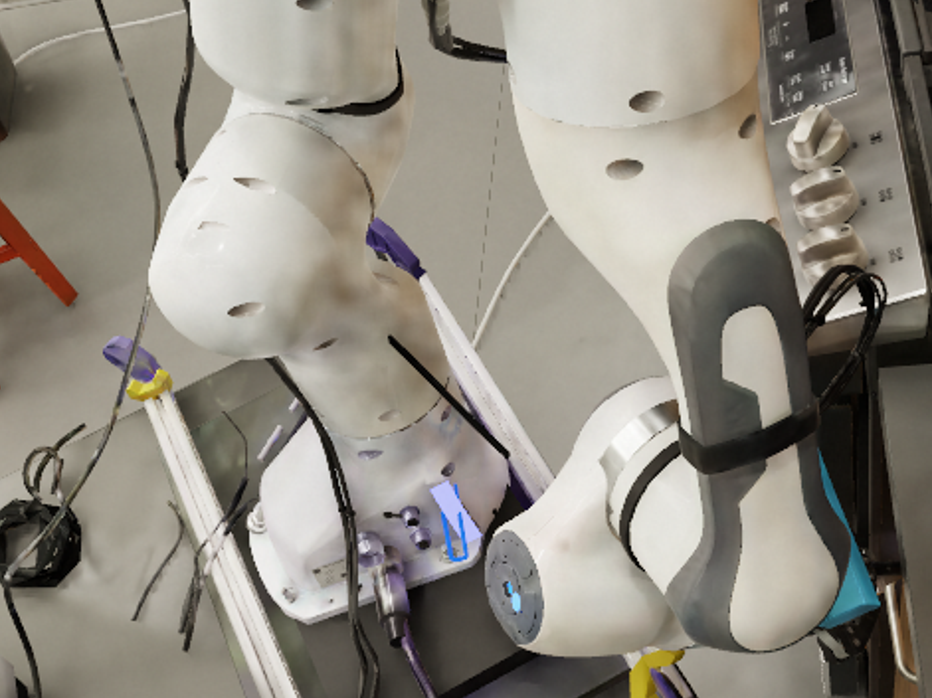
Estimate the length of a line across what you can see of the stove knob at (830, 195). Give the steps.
Real size ≈ 4.9 cm
Endpoints: (793, 206), (854, 189)
Size in the image = √((854 - 793)² + (206 - 189)²) = 63 px
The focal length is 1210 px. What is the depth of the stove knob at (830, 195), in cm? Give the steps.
Depth = focal length · real size / size in the image = 1210 · 4.9 / 63 = 94.1 cm
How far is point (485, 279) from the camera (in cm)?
239.1
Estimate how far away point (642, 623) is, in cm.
71.6
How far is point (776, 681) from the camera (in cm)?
174.7
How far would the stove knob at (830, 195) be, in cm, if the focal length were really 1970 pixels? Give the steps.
Depth = focal length · real size / size in the image = 1970 · 4.9 / 63 = 153.2 cm
